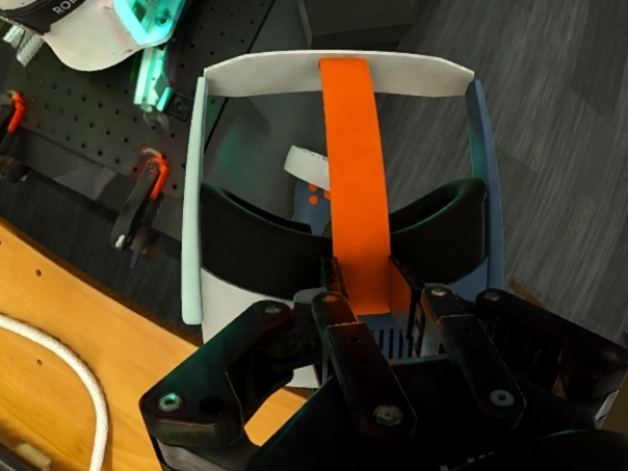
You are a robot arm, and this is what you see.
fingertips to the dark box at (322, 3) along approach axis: 246 millimeters
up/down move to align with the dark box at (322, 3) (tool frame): up by 181 millimeters
